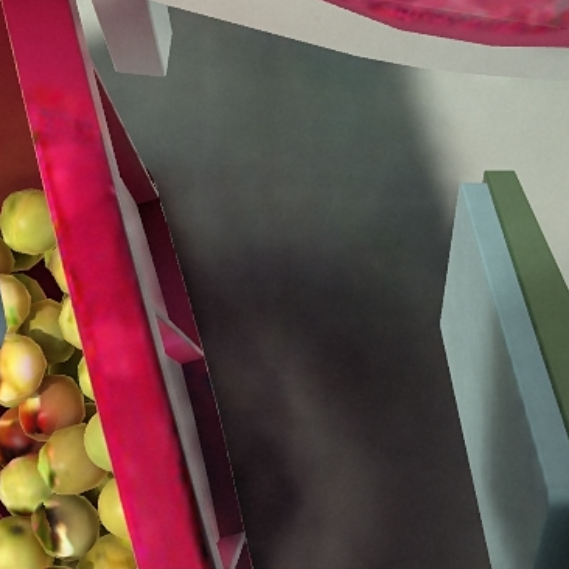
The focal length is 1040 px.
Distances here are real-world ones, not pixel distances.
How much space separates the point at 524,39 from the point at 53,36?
0.144 meters

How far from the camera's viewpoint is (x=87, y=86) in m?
0.295

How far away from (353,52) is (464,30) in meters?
0.070

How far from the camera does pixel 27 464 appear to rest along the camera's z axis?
1.610ft

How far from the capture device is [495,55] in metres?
0.267

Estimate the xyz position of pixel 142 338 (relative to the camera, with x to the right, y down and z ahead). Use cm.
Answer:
(-3.9, 1.4, 28.2)

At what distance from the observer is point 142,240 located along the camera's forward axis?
53.5 cm

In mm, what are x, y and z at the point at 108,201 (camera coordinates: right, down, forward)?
(-49, -23, 289)

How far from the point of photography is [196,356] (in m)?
0.541

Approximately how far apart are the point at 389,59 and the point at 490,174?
0.556 ft

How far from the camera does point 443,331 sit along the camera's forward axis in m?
0.131

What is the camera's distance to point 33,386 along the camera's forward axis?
473 mm

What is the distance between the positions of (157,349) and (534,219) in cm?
18.4

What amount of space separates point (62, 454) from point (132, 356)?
0.647 ft

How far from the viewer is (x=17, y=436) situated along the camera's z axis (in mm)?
504

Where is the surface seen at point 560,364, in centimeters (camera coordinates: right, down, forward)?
(2.5, 0.7, 9.6)

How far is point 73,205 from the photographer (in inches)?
11.34
